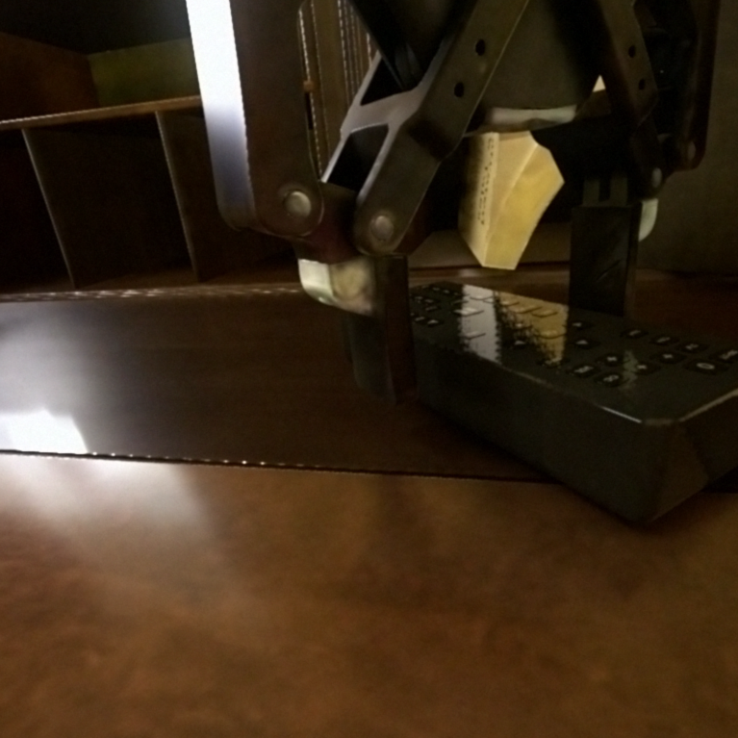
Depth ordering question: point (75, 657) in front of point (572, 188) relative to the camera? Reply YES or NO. YES
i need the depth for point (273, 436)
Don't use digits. one hundred fifty-three millimetres
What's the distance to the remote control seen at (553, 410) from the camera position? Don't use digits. one hundred eight millimetres
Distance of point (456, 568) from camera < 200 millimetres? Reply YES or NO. YES
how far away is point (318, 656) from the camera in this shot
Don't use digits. eighty-seven millimetres
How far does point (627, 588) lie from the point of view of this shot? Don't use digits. ninety-one millimetres
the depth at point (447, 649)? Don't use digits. eighty-five millimetres
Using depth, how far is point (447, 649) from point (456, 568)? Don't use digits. seventeen millimetres
